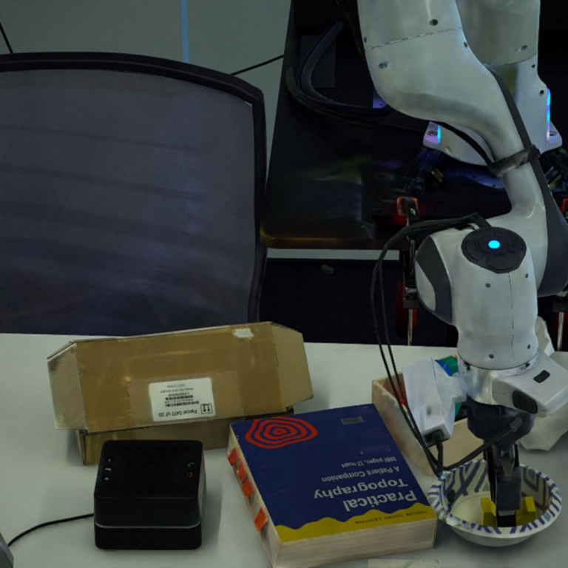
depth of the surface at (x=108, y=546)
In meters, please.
2.26 metres
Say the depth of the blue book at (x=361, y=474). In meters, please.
2.31 metres
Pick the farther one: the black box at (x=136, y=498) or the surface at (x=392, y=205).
the surface at (x=392, y=205)
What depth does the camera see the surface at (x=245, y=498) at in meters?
2.34 metres
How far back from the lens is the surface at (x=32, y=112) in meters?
2.83 metres
